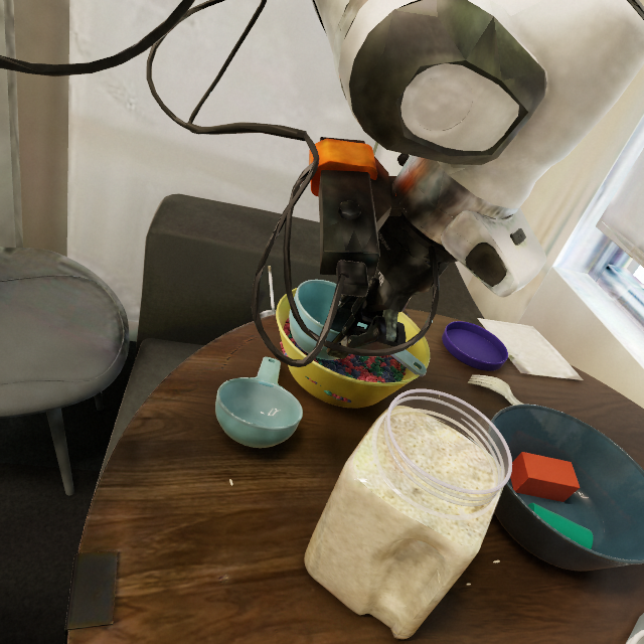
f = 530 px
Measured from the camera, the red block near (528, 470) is 52.3 cm away.
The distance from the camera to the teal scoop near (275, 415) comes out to 52.1 cm.
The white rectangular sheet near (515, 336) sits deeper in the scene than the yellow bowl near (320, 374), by 29.2 cm.
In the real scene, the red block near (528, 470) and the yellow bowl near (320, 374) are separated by 22.7 cm, point to point.
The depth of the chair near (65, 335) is 145.4 cm.
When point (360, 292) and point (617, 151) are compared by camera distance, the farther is point (617, 151).
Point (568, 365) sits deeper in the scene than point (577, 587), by 30.9 cm.
